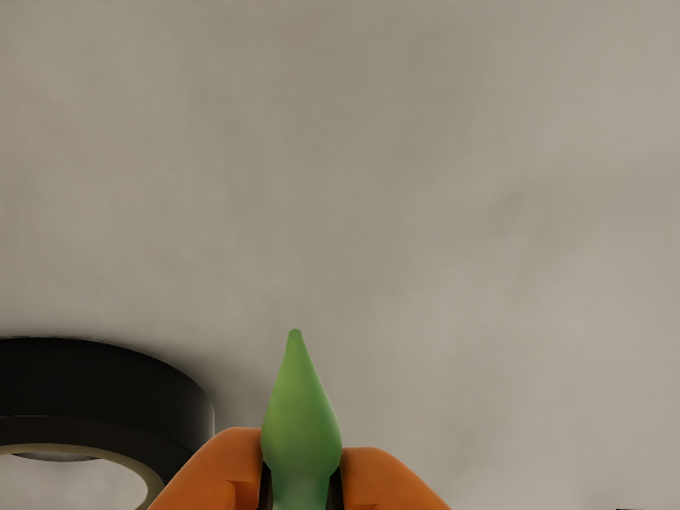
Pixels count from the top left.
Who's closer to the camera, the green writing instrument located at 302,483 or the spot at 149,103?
the green writing instrument located at 302,483

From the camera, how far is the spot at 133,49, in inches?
The camera is 3.1 inches from the spot at 133,49.

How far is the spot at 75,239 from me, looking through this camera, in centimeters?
Its depth is about 10.2 centimeters.

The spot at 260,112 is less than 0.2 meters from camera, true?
yes

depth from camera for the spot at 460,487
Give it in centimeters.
Roughly 19.8 centimeters from the viewpoint.

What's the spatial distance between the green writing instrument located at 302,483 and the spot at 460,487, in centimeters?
Just about 14.9 centimeters.

